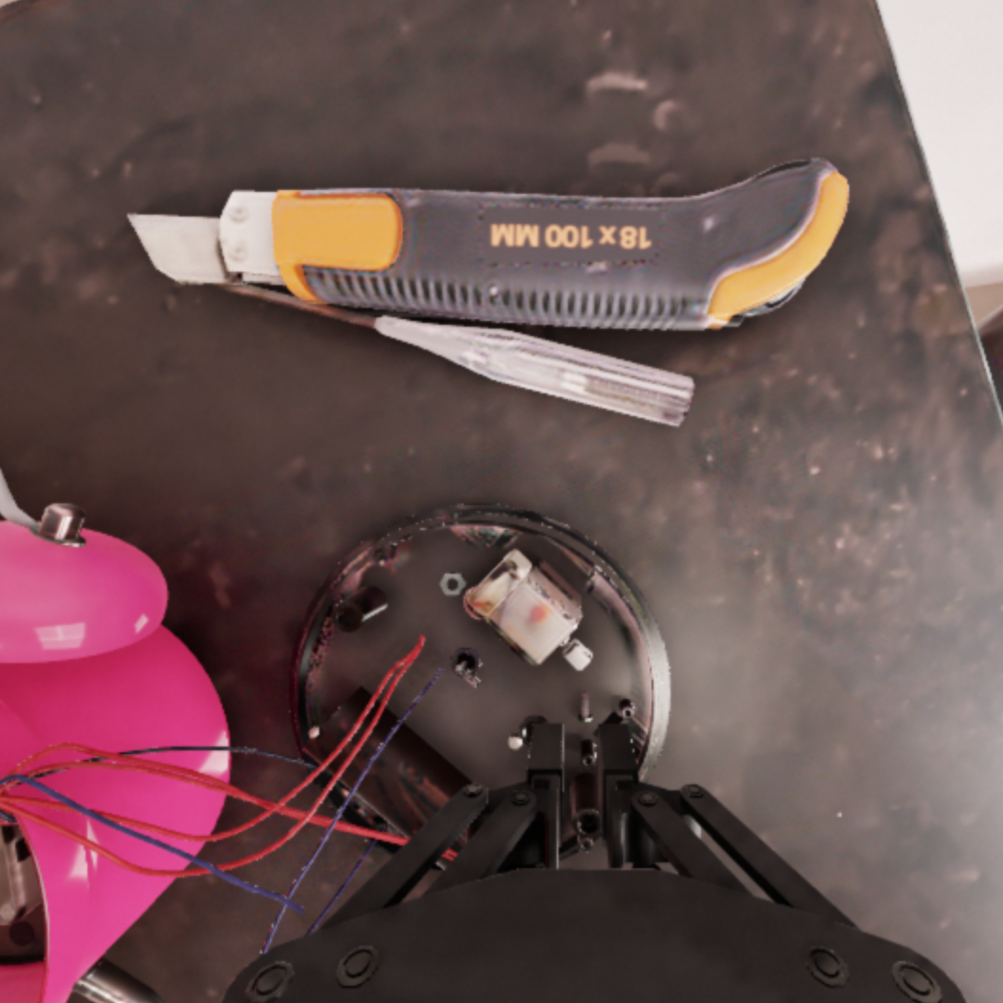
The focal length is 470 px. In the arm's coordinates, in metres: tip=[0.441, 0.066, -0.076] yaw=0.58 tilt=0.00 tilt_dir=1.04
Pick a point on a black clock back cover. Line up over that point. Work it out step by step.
Black clock back cover: pixel (403, 739)
Spot straight below the gripper: (579, 720)
Gap right in the picture ≈ -0.053 m
Gap up in the picture ≈ -0.004 m
Picture right, in the arm's axes = (cos(yaw), sin(yaw)) = (cos(0.58), sin(0.58)) = (0.836, 0.548)
Picture up, in the arm's axes = (-sin(yaw), cos(yaw)) = (-0.548, 0.836)
Move = gap right × picture right + gap up × picture up = -0.053 × (0.836, 0.548) + (-0.004) × (-0.548, 0.836) = (-0.042, -0.032) m
Goal = tip + move = (0.441, 0.066) + (-0.042, -0.032) = (0.399, 0.034) m
Length of the move = √((-0.042)² + (-0.032)²) = 0.053 m
Lined up before moving (within 0.02 m)? 0.053 ≥ 0.02, so no
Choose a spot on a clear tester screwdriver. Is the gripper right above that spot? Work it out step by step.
Clear tester screwdriver: pixel (565, 375)
Spot straight below the gripper: (579, 720)
Gap right in the picture ≈ -0.004 m
Gap up in the picture ≈ 0.103 m
Picture right, in the arm's axes = (cos(yaw), sin(yaw)) = (cos(0.58), sin(0.58)) = (0.836, 0.548)
Picture up, in the arm's axes = (-sin(yaw), cos(yaw)) = (-0.548, 0.836)
Move = gap right × picture right + gap up × picture up = -0.004 × (0.836, 0.548) + 0.103 × (-0.548, 0.836) = (-0.060, 0.084) m
Goal = tip + move = (0.441, 0.066) + (-0.060, 0.084) = (0.381, 0.150) m
Length of the move = √((-0.060)² + 0.084²) = 0.103 m
Lined up (within 0.02 m)? 0.103 ≥ 0.02, so no
